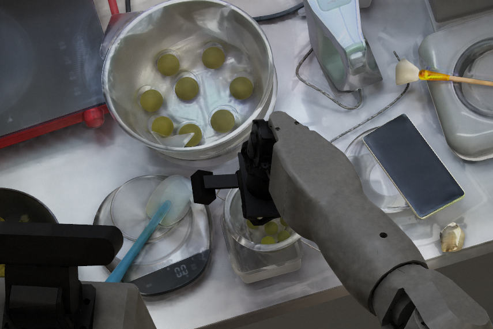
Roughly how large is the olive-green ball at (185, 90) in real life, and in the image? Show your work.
Real size: about 3.6 cm
Endpoints: (181, 99), (192, 77)
Apparent size = sqrt((192 - 181)^2 + (99 - 77)^2) = 25 px
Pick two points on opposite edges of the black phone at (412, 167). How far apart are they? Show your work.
Real size: about 8.1 cm
Endpoints: (392, 182), (434, 152)
Apparent size = sqrt((434 - 392)^2 + (182 - 152)^2) = 52 px
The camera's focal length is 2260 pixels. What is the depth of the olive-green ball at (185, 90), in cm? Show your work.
Depth = focal length * real size / apparent size = 2260 * 3.6 / 25 = 325.4 cm
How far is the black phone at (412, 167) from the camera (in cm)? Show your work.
Depth = focal length * real size / apparent size = 2260 * 8.1 / 52 = 352.0 cm
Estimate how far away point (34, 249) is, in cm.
236.9
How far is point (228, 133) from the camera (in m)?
3.387
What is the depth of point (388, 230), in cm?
291.1
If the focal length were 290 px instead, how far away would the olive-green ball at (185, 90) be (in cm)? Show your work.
Depth = focal length * real size / apparent size = 290 * 3.6 / 25 = 41.8 cm
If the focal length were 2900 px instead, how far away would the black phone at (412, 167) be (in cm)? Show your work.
Depth = focal length * real size / apparent size = 2900 * 8.1 / 52 = 451.7 cm
